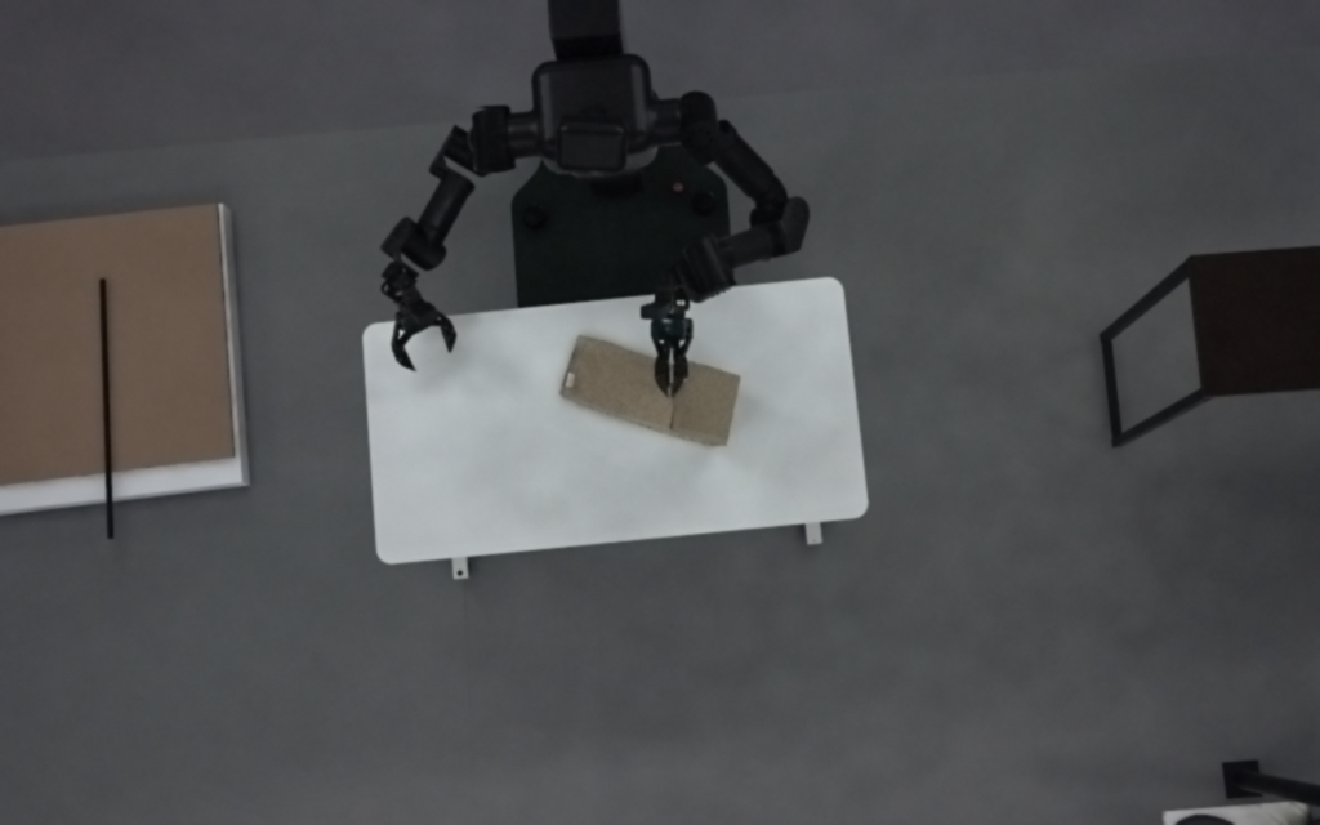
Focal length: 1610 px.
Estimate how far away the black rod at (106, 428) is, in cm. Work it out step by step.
Actual size ≈ 76.3 cm
Opposite edges: (102, 278), (110, 538)
Size in pixels = sqrt((110 - 102)^2 + (538 - 278)^2) = 260 px
Distance from the camera = focal length * actual size / size in pixels = 1610 * 76.3 / 260 = 472.5 cm
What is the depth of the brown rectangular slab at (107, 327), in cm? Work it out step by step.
Actual size ≈ 76.6 cm
Opposite edges: (100, 215), (117, 471)
Size in pixels = sqrt((117 - 100)^2 + (471 - 215)^2) = 257 px
Distance from the camera = focal length * actual size / size in pixels = 1610 * 76.6 / 257 = 479.9 cm
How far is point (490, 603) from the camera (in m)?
4.646
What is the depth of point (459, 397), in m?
3.940
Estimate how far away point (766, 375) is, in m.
3.922
